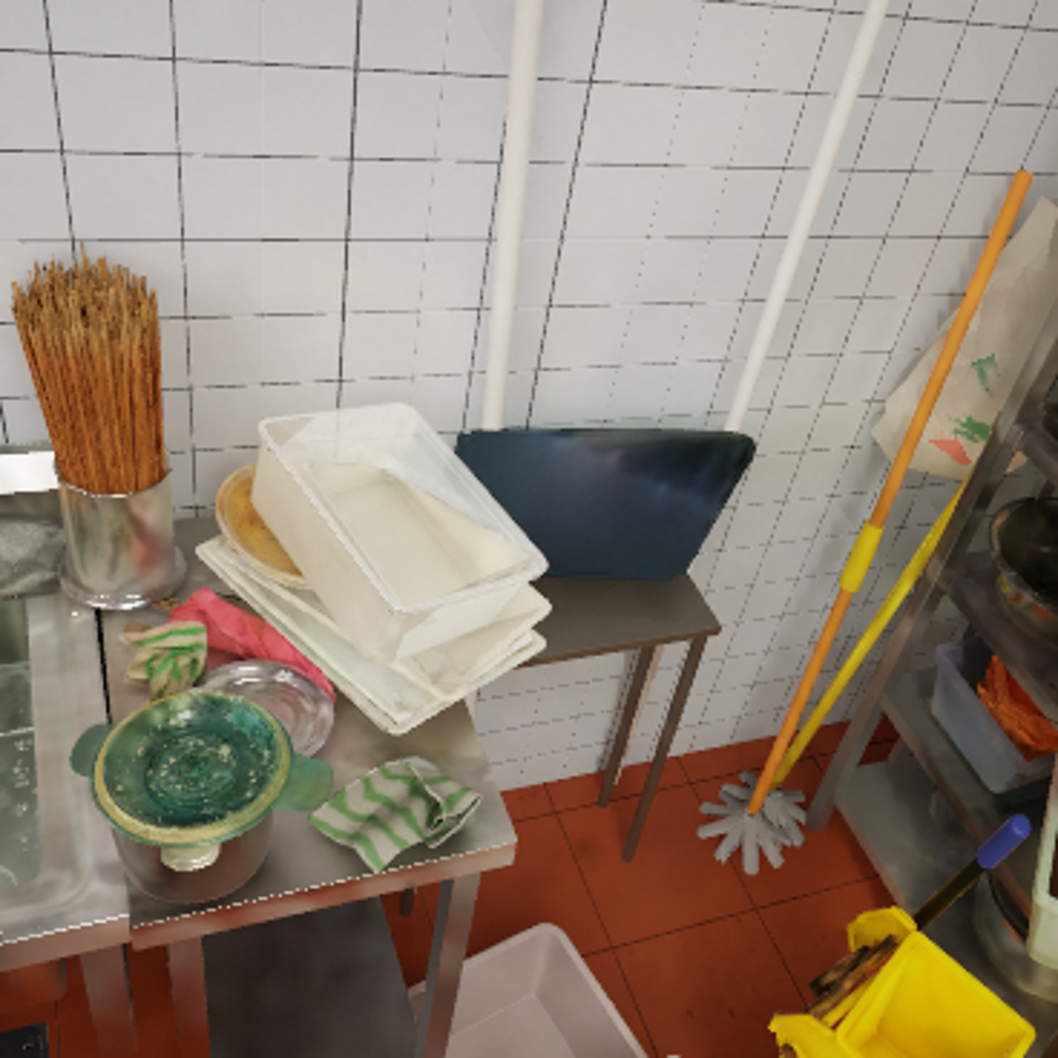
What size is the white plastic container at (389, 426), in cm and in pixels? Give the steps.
True span: about 34.1 cm
Edge pixels: (310, 411), (471, 632)
Span in the image = sqrt((471 - 310)^2 + (632 - 411)^2) = 273 px
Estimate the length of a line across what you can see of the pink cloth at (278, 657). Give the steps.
True span: about 21.1 cm
Edge pixels: (185, 603), (333, 689)
Span in the image = sqrt((333 - 185)^2 + (689 - 603)^2) = 171 px
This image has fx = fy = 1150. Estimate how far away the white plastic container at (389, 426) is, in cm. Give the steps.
Depth = focal length * true span / span in the image = 1150 * 34.1 / 273 = 143.6 cm
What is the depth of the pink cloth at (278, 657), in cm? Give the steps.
Depth = focal length * true span / span in the image = 1150 * 21.1 / 171 = 141.9 cm
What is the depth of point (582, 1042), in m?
1.889
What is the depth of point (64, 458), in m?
1.302
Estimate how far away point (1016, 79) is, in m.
1.587
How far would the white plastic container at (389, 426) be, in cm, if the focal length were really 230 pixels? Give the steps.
Depth = focal length * true span / span in the image = 230 * 34.1 / 273 = 28.7 cm
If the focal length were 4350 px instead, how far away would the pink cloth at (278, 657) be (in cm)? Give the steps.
Depth = focal length * true span / span in the image = 4350 * 21.1 / 171 = 536.8 cm
